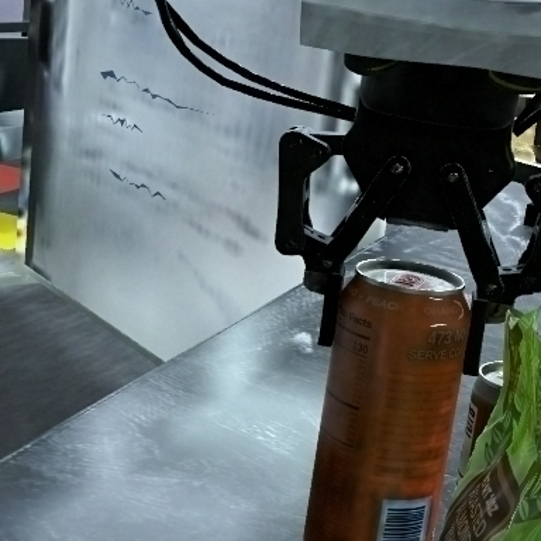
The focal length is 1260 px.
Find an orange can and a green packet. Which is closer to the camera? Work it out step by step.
Orange can: pixel (372, 499), depth ≈ 61.2 cm
Green packet: pixel (509, 486), depth ≈ 46.1 cm
Compare the depths: 46.1 < 61.2
Closer to the camera: green packet
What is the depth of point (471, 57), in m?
0.494
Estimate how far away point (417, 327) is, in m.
0.590
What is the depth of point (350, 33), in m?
0.498
